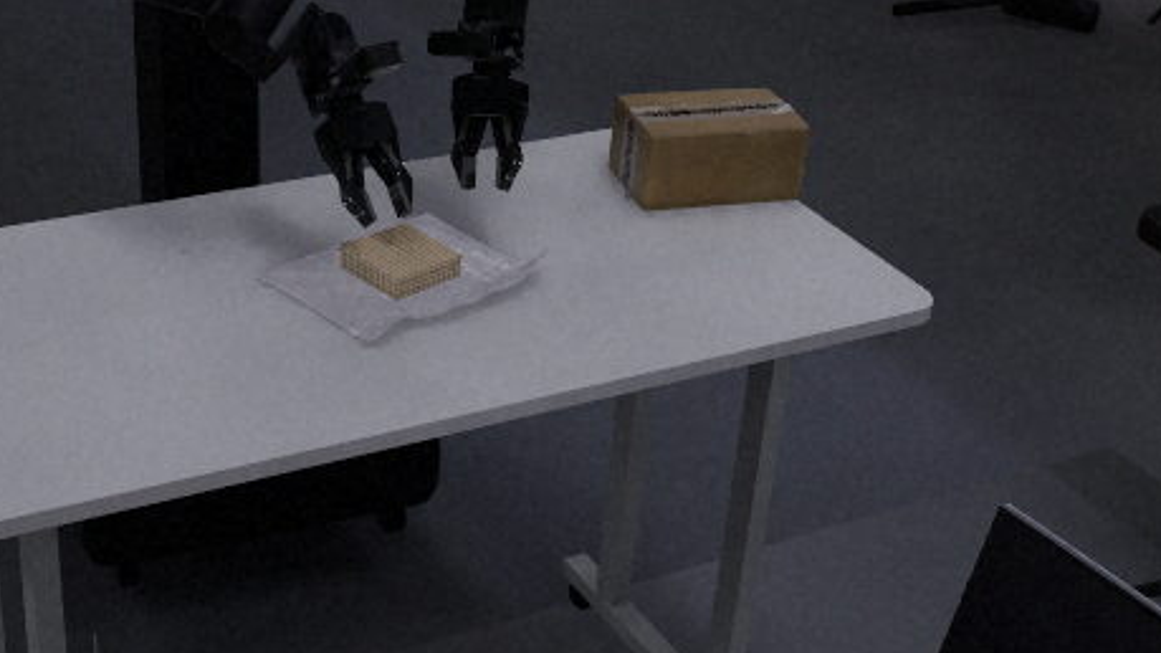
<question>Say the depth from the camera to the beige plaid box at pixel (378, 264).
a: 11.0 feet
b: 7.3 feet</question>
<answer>b: 7.3 feet</answer>
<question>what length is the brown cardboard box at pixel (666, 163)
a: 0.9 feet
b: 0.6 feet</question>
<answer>a: 0.9 feet</answer>
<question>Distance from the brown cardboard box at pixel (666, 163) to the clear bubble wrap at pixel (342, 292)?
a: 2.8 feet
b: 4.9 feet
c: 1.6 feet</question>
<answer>c: 1.6 feet</answer>
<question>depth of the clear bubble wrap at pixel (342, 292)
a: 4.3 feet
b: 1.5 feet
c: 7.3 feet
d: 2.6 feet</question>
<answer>c: 7.3 feet</answer>
